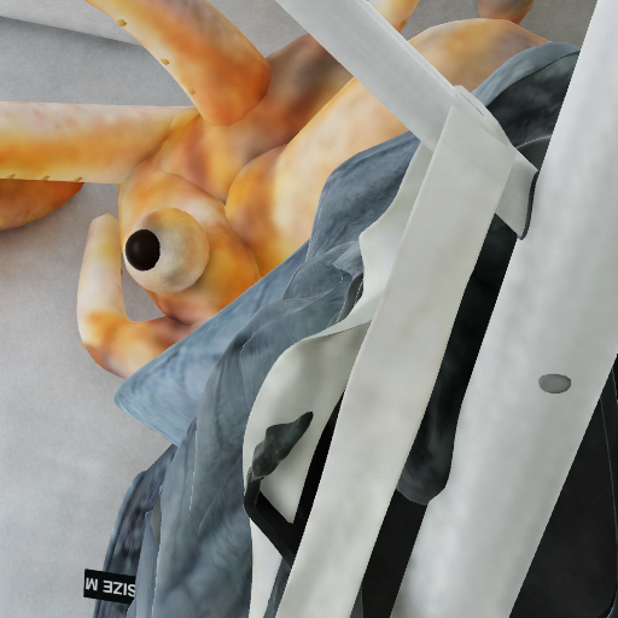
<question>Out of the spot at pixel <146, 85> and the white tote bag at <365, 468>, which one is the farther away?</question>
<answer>Between the white tote bag at <365, 468> and the spot at pixel <146, 85>, the one that lies farther from the camera is the spot at pixel <146, 85>.</answer>
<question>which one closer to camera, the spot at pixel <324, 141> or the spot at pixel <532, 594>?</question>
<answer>Between the spot at pixel <532, 594> and the spot at pixel <324, 141>, the nearer to the camera turns out to be the spot at pixel <532, 594>.</answer>
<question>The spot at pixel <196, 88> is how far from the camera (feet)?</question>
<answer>From the lens, the spot at pixel <196, 88> is about 5.9ft away.</answer>
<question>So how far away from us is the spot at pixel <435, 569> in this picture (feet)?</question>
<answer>Measured from the camera, the spot at pixel <435, 569> is 2.7ft away.</answer>
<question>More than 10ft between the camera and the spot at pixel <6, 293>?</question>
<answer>no</answer>
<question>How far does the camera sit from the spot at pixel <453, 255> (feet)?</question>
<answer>The camera sees the spot at pixel <453, 255> at a depth of 2.3ft.</answer>
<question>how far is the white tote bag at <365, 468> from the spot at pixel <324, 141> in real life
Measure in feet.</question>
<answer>distance from the spot at pixel <324, 141> to the white tote bag at <365, 468> is roughly 3.2ft</answer>
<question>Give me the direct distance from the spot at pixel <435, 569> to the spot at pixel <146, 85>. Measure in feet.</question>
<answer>The vector from the spot at pixel <435, 569> to the spot at pixel <146, 85> has a length of 4.1ft.</answer>
